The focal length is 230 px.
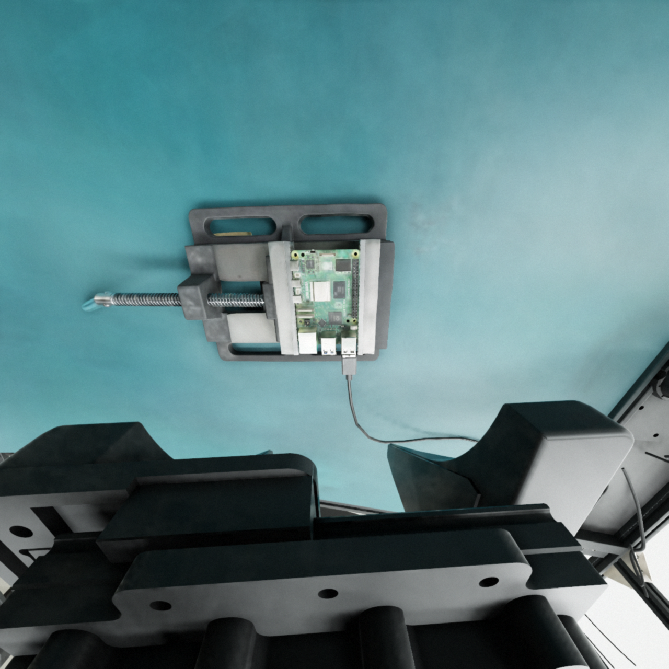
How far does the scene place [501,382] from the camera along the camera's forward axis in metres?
0.290

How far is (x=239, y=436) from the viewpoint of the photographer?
335 mm

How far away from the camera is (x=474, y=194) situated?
0.717 ft

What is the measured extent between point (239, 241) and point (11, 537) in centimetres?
23.3

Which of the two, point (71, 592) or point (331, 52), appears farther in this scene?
point (331, 52)

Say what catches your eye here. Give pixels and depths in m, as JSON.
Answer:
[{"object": "green circuit board", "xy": [338, 293], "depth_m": 0.200}]

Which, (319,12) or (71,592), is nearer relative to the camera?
(71,592)

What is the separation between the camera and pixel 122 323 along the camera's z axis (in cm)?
27.7

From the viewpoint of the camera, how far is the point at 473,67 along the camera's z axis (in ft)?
0.614

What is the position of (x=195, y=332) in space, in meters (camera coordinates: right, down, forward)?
(-0.167, -0.002, 0.279)

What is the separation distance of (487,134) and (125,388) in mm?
495

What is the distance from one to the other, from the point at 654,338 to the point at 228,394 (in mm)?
504

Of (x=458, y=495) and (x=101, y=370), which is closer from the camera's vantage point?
(x=458, y=495)

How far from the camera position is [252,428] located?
330mm

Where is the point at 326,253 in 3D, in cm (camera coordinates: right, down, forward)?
(-0.6, -6.4, 18.4)

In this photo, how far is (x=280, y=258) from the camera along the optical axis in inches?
7.49

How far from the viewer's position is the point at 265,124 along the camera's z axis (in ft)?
0.671

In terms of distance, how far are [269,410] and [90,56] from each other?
374 mm
